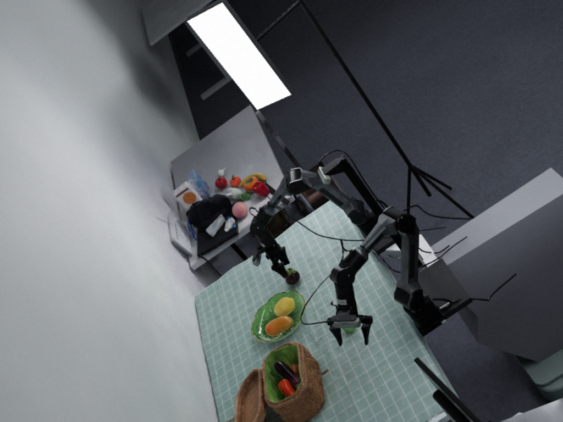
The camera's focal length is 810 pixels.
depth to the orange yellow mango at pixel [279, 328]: 3.08 m
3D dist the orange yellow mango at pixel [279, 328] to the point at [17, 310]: 1.16 m
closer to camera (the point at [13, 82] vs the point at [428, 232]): the point at [13, 82]
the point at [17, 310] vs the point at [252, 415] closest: the point at [17, 310]
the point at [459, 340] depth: 3.61 m
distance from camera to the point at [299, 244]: 3.48 m
